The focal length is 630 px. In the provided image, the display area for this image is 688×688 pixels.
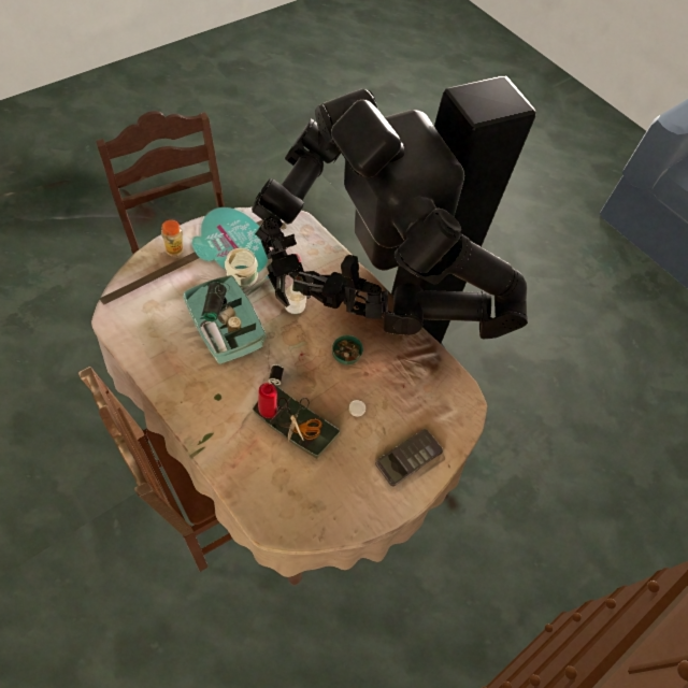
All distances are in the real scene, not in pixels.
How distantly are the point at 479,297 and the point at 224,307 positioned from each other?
2.292 feet

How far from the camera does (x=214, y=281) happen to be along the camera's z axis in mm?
1766

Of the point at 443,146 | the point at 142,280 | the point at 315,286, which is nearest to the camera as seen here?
the point at 443,146

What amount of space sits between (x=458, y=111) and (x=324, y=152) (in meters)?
0.548

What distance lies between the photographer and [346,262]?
156.4 centimetres

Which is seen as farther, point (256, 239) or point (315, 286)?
point (256, 239)

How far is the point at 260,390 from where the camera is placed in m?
1.531

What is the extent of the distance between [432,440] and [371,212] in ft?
1.950

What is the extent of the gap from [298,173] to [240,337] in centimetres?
49.9

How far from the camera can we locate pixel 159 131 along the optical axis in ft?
6.684

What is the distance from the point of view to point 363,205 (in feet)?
5.066

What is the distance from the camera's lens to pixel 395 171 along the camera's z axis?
1422 millimetres

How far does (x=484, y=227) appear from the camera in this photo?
175.5 centimetres

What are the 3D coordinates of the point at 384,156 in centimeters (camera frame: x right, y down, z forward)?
(8.6, -40.2, 135.8)

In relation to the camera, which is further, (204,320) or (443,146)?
(204,320)

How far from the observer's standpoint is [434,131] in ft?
4.906

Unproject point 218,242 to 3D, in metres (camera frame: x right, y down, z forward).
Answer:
(-0.377, -0.306, 1.911)

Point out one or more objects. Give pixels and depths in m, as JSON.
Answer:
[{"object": "ruler", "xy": [170, 268], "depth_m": 1.847}, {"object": "white open jar", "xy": [239, 254], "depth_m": 1.832}, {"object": "wooden chair", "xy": [148, 166], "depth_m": 2.110}]
